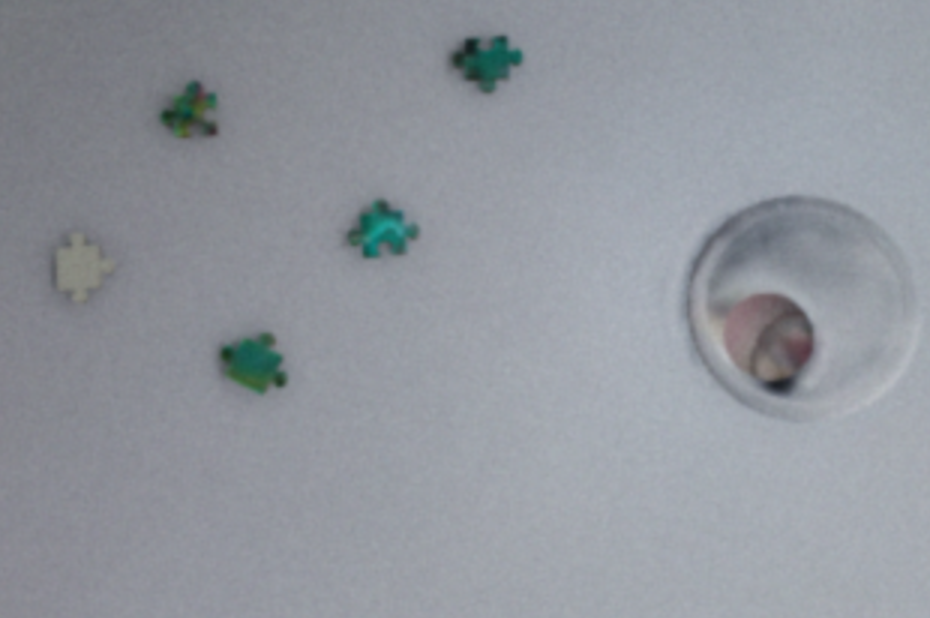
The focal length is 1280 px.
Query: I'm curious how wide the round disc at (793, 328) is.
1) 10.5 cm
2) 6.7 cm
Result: 2)
